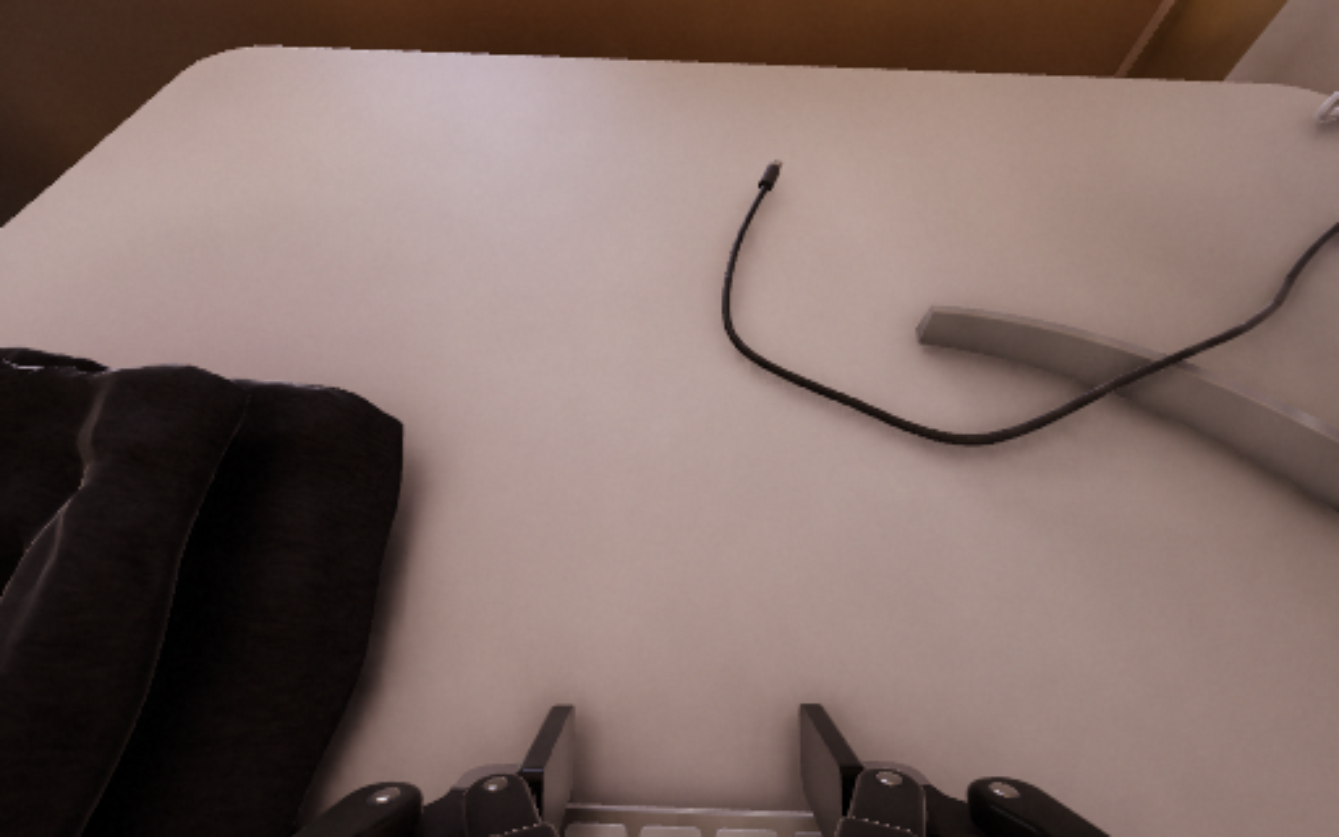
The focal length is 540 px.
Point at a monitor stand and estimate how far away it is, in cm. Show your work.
Location: (1243, 417)
Edge pixels: (1228, 447), (1257, 392)
Size in the image = √((1257 − 1228)² + (447 − 392)²) = 62 px
True size ≈ 2.2 cm
Depth = focal length × true size / size in the image = 540 × 2.2 / 62 = 19.2 cm
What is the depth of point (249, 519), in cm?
15.3
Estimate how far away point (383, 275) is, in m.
0.248
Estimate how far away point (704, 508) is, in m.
0.185
